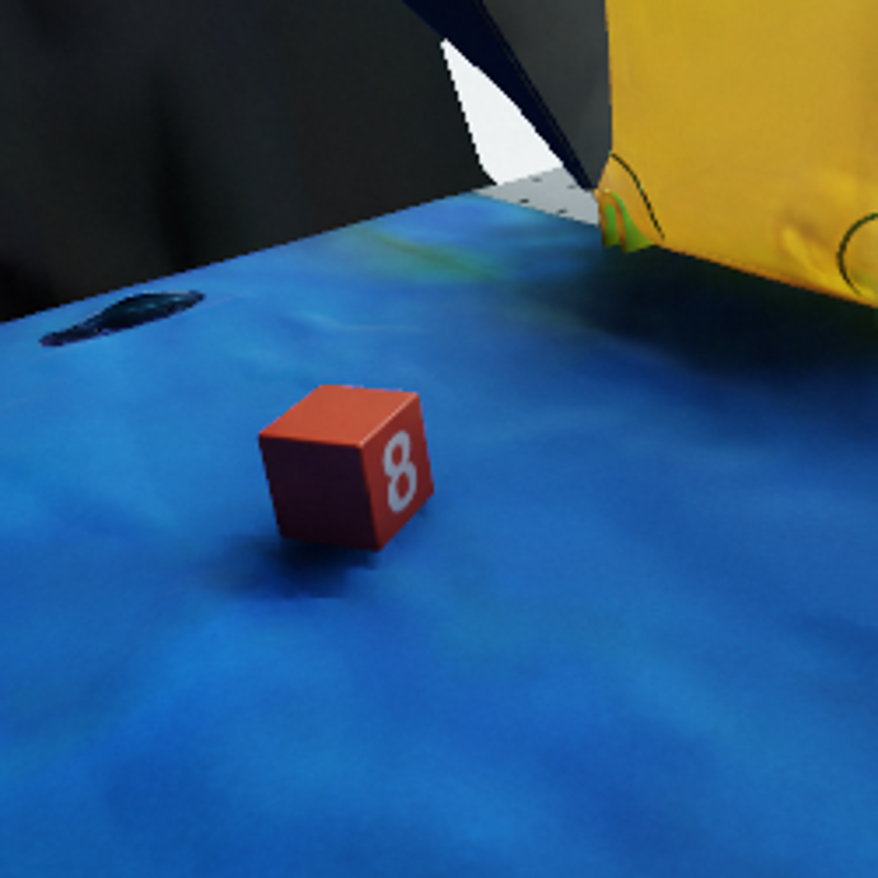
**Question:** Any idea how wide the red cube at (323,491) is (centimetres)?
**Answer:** 4.2 cm.

